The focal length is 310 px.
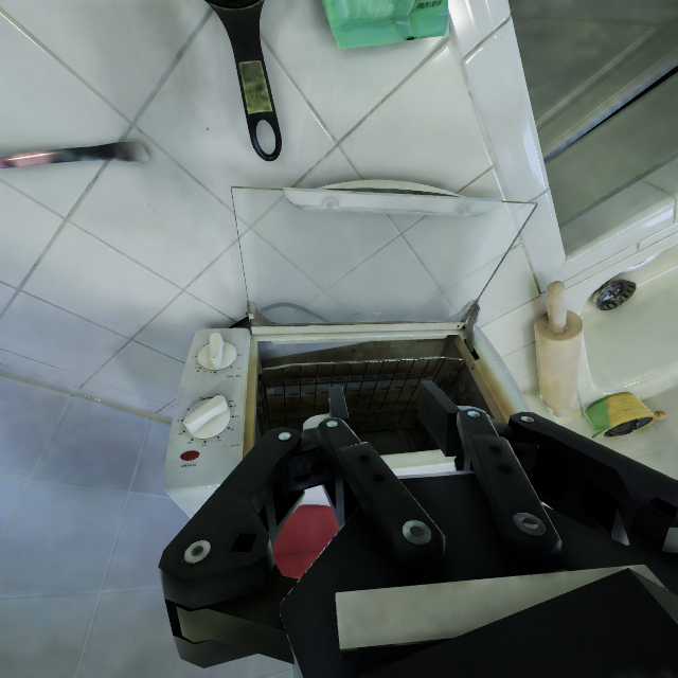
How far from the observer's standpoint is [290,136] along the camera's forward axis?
251mm

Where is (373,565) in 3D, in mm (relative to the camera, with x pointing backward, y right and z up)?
(-68, 8, -50)

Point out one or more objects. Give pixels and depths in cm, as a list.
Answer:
- wooden rolling pin [561, 333]: 43.6 cm
- sink strainer [608, 303]: 77.0 cm
- black measuring cup [250, 58]: 18.6 cm

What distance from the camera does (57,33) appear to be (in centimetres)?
19.3

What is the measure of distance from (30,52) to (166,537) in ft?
1.75

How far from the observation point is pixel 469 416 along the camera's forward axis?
12.1 centimetres

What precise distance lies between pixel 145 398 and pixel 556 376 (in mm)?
663

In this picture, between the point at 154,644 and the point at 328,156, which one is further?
the point at 154,644

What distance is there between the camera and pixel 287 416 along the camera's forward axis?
0.52m

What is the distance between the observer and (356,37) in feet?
0.65

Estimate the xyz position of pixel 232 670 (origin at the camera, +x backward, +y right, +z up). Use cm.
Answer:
(-42.7, -14.7, -45.9)

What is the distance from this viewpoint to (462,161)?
0.29 metres

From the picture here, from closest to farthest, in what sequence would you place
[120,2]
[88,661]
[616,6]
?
[120,2] < [88,661] < [616,6]

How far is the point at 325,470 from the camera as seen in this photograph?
0.383 feet

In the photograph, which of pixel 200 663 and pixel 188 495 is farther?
pixel 188 495

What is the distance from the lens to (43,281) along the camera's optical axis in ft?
1.03

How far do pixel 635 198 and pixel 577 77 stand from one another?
31.9 centimetres

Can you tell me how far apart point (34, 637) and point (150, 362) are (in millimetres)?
294
